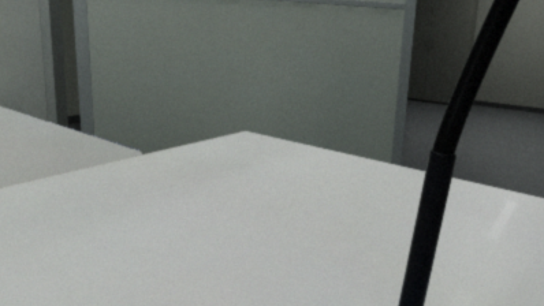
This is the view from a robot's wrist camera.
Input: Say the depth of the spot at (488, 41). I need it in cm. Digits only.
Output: 15.8
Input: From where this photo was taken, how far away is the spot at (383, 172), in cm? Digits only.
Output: 56.3
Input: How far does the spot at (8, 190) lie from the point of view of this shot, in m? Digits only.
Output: 0.497
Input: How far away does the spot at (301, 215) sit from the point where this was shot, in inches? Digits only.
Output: 17.0
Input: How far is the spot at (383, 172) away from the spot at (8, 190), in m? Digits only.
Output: 0.458
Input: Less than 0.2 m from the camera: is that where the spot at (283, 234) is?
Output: No
